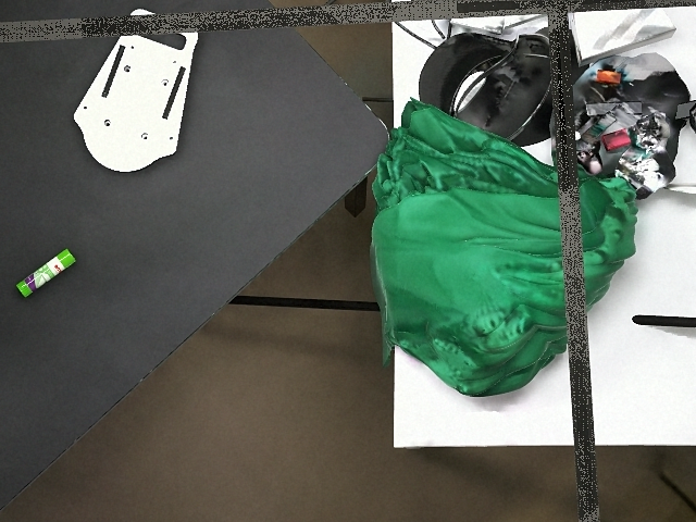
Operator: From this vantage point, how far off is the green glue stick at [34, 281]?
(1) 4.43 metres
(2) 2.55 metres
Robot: 1
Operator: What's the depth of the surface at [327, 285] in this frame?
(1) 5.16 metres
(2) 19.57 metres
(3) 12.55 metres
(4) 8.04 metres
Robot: 1
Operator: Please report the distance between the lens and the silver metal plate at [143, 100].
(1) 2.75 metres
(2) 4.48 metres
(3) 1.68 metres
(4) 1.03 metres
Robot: 2
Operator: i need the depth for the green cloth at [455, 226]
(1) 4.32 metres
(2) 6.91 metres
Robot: 1
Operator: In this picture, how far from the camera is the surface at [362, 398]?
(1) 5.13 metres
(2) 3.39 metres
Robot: 1
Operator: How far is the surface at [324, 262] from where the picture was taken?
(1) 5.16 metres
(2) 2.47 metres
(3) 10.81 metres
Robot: 1
